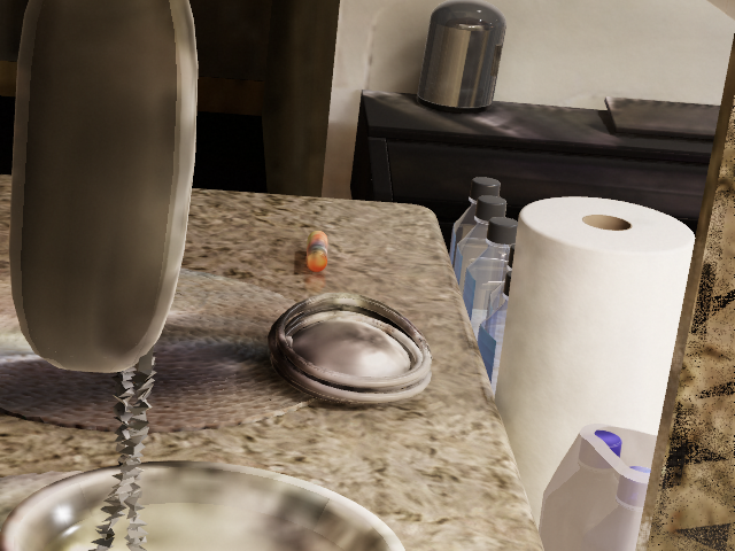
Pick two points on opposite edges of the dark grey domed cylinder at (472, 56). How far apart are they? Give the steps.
True span: about 12.4 cm
Edges: (424, 49), (499, 61)
Span in pixels = sqrt((499 - 424)^2 + (61 - 49)^2) = 76 px
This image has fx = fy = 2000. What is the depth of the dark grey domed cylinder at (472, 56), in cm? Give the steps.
Distance from the camera = focal length * true span / span in pixels = 2000 * 12.4 / 76 = 326.3 cm
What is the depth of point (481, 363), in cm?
180.0
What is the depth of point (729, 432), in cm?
102.9
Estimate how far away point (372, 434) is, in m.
1.62
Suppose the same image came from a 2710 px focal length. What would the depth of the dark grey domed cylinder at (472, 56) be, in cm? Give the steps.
Distance from the camera = focal length * true span / span in pixels = 2710 * 12.4 / 76 = 442.2 cm
